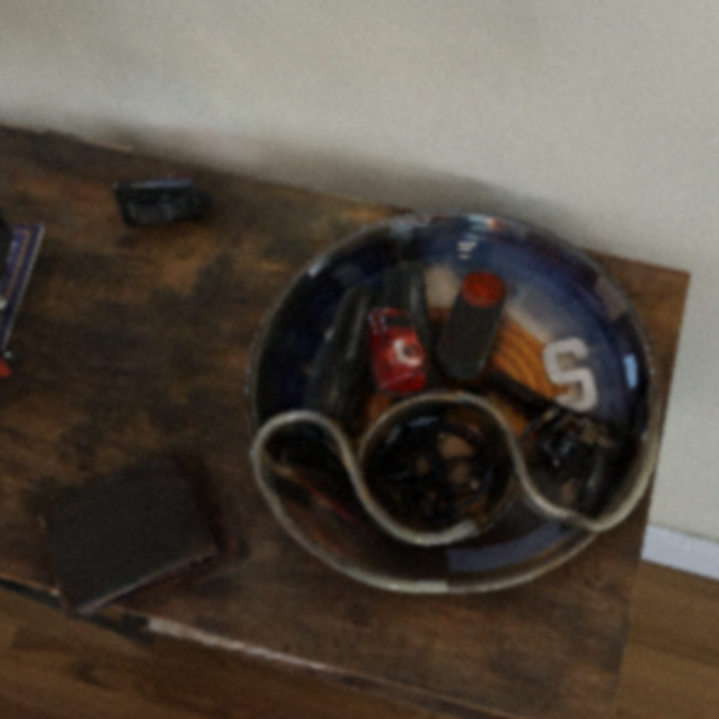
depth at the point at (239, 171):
0.73 m
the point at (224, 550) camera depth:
0.58 m
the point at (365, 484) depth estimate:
0.54 m
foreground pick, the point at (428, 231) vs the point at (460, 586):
the point at (460, 586)
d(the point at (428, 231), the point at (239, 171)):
0.19 m
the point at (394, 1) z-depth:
0.51 m
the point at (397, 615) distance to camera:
0.54 m
